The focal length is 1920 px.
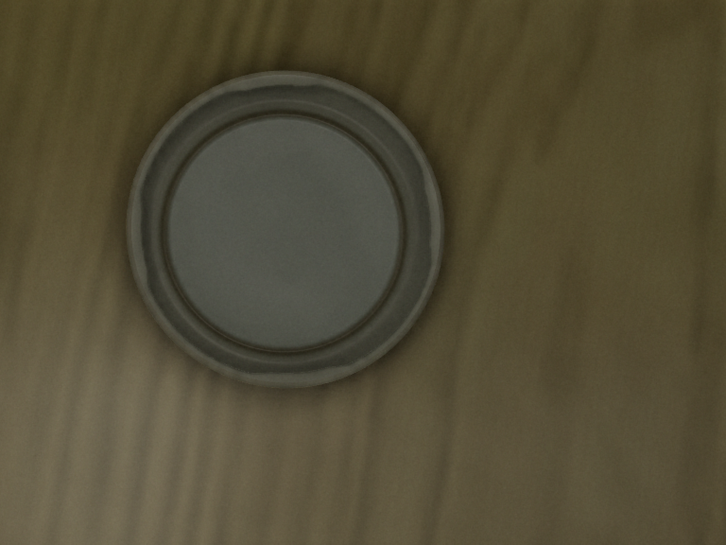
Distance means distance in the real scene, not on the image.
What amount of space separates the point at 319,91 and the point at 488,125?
1.33 inches

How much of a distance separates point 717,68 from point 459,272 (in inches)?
2.58

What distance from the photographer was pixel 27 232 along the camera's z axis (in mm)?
362

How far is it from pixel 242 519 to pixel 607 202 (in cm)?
9.3

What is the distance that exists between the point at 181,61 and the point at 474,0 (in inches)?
2.30

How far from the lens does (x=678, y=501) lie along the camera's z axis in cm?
37.1

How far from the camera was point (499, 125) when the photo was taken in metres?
0.374

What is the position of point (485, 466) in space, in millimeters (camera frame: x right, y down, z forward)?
(23, 37, 367)

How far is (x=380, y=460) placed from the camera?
36.5cm

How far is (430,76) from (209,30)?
0.143 ft

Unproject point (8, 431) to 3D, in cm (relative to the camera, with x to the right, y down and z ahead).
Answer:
(-6.6, 3.0, 35.8)

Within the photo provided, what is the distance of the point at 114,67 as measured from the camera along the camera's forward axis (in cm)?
36.7

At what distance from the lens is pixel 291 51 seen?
37.1 centimetres

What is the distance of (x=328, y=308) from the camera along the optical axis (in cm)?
36.5

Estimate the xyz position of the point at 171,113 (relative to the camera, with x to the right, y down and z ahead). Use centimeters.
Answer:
(-3.7, -3.0, 36.7)

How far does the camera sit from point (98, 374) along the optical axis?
1.184 feet

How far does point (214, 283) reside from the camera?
363 mm

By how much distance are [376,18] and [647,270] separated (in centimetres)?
7.2
